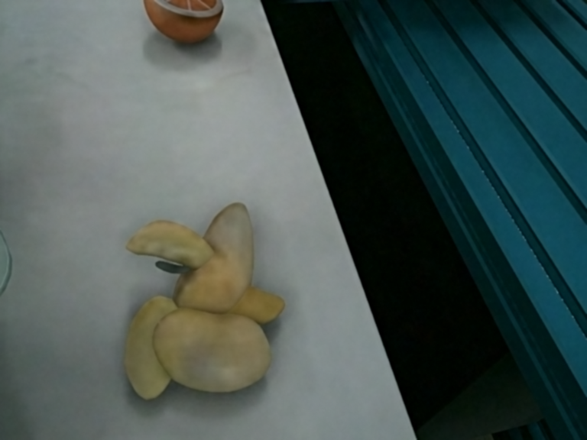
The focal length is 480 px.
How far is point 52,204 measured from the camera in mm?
271

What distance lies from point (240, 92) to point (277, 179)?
8.5 centimetres

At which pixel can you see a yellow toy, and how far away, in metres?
(202, 323), 0.200 metres

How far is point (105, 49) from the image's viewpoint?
1.184ft

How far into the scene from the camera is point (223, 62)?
0.36 meters

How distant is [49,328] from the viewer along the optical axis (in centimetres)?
22.8

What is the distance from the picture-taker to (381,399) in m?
0.22

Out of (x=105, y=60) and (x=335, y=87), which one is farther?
(x=335, y=87)

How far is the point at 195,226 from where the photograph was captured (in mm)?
271

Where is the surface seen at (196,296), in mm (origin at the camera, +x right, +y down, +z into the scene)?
(-42, 33, 206)

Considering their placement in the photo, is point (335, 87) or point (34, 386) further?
point (335, 87)

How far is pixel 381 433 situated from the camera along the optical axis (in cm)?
21.3

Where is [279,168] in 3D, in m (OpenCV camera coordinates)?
(-0.009, -0.033, 0.303)

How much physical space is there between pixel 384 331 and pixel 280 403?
0.950 ft

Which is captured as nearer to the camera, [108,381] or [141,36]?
[108,381]

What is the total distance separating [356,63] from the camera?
18.22 inches

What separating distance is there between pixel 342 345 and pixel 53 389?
0.435 ft

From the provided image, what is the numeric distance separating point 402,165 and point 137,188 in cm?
21.6
